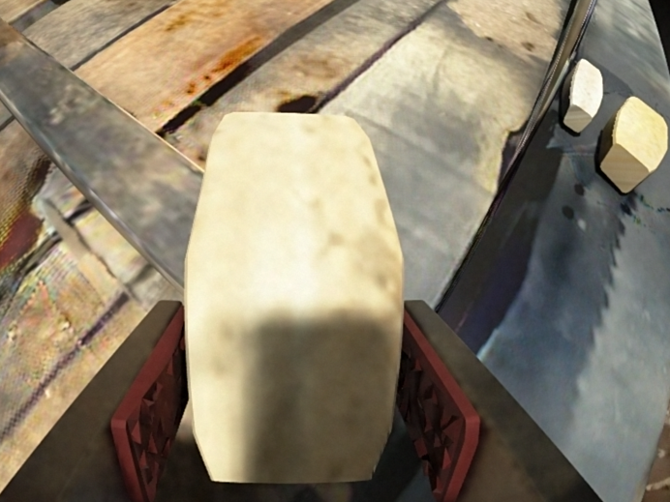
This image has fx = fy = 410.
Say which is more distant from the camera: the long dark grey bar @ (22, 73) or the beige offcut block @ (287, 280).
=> The long dark grey bar is further away.
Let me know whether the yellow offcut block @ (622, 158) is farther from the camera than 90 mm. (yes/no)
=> Yes
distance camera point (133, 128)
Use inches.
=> Approximately 5.8 in.
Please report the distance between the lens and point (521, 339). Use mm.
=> It's roughly 150 mm from the lens.
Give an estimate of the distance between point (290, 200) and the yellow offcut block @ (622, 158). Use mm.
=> roughly 199 mm
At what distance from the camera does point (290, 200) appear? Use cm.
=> The camera is 8.0 cm from point (290, 200).
